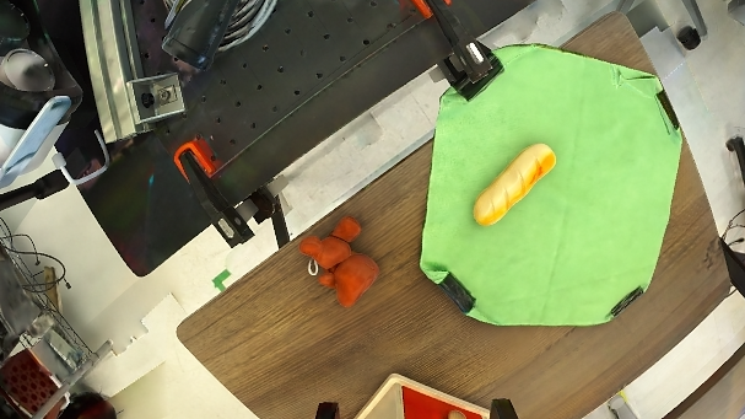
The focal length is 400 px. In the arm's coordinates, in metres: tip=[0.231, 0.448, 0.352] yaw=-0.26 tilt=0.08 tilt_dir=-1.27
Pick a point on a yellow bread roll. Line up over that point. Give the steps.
Yellow bread roll: at (511, 191)
Where the gripper would land: (389, 224)
Offset right in the image ≈ 0.112 m
Offset up in the image ≈ 0.038 m
Image right, in the arm's axes = (cos(yaw), sin(yaw)) = (cos(-0.26), sin(-0.26)) = (0.966, -0.257)
Image up, in the arm's axes = (-sin(yaw), cos(yaw)) = (0.257, 0.966)
Move = offset right × image right + offset up × image up = 0.112 × (0.966, -0.257) + 0.038 × (0.257, 0.966) = (0.118, 0.008) m
New position = tip + move = (0.231, 0.448) + (0.118, 0.008) = (0.349, 0.456) m
Distance to move = √(0.118² + 0.008²) = 0.118 m
Lined up already (within 0.02 m)? 0.118 ≥ 0.02, so no
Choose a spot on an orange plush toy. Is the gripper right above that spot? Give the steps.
Orange plush toy: at (338, 256)
Where the gripper would land: (389, 224)
Offset right in the image ≈ -0.047 m
Offset up in the image ≈ -0.021 m
Image right, in the arm's axes = (cos(yaw), sin(yaw)) = (cos(-0.26), sin(-0.26)) = (0.966, -0.257)
Image up, in the arm's axes = (-sin(yaw), cos(yaw)) = (0.257, 0.966)
Move = offset right × image right + offset up × image up = -0.047 × (0.966, -0.257) + (-0.021) × (0.257, 0.966) = (-0.051, -0.008) m
New position = tip + move = (0.231, 0.448) + (-0.051, -0.008) = (0.180, 0.440) m
Distance to move = √((-0.051)² + (-0.008)²) = 0.052 m
Lined up (within 0.02 m)? 0.052 ≥ 0.02, so no
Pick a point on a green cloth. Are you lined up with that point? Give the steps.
Green cloth: at (624, 123)
Where the gripper would land: (389, 224)
Offset right in the image ≈ 0.251 m
Offset up in the image ≈ 0.104 m
Image right, in the arm's axes = (cos(yaw), sin(yaw)) = (cos(-0.26), sin(-0.26)) = (0.966, -0.257)
Image up, in the arm's axes = (-sin(yaw), cos(yaw)) = (0.257, 0.966)
Move = offset right × image right + offset up × image up = 0.251 × (0.966, -0.257) + 0.104 × (0.257, 0.966) = (0.269, 0.036) m
New position = tip + move = (0.231, 0.448) + (0.269, 0.036) = (0.500, 0.484) m
Distance to move = √(0.269² + 0.036²) = 0.271 m
Lined up (within 0.02 m)? 0.271 ≥ 0.02, so no
